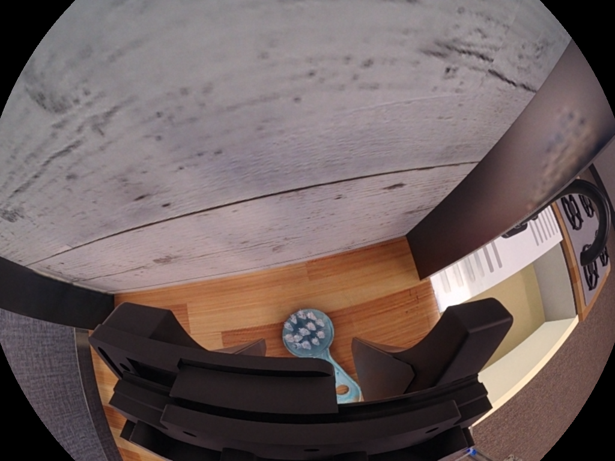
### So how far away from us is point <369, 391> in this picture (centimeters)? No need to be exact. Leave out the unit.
10

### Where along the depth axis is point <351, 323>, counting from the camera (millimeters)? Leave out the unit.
177

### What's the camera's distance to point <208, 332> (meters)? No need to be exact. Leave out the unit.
0.17

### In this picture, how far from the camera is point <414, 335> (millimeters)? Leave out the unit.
171

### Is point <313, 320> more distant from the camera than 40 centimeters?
no

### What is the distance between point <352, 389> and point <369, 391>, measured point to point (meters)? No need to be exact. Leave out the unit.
0.07

